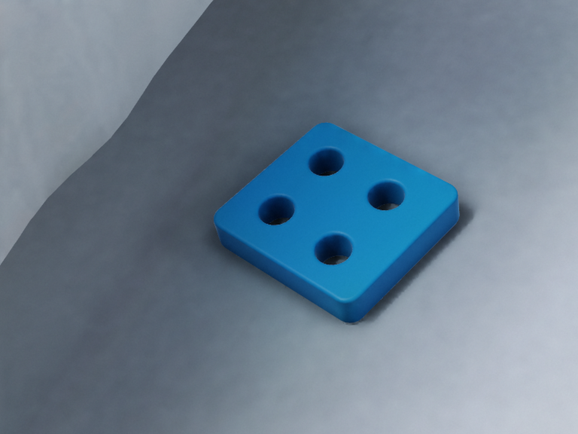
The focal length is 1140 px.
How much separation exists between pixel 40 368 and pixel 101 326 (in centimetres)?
1.9

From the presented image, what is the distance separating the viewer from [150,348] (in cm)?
28.6

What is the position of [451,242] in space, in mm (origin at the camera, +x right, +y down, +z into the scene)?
(42, 6, 292)

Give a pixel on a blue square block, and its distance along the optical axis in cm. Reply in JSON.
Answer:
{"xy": [373, 255], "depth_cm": 28.0}

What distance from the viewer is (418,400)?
0.265 meters

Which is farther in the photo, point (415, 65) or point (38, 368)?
point (415, 65)

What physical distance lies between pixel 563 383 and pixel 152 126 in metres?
0.141

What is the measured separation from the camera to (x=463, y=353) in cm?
27.1

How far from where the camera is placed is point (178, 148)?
32.7 centimetres

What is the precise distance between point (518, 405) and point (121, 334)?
0.328 feet

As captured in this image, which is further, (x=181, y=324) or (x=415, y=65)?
(x=415, y=65)

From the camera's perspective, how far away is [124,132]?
13.18 inches

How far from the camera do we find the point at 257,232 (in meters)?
0.291

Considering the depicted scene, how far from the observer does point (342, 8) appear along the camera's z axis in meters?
0.354

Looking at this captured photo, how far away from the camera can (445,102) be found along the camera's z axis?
32.2cm

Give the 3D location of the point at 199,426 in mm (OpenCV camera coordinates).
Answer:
(-21, 49, 270)

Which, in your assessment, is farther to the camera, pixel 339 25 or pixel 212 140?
pixel 339 25

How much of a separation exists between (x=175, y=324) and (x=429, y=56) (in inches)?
4.39
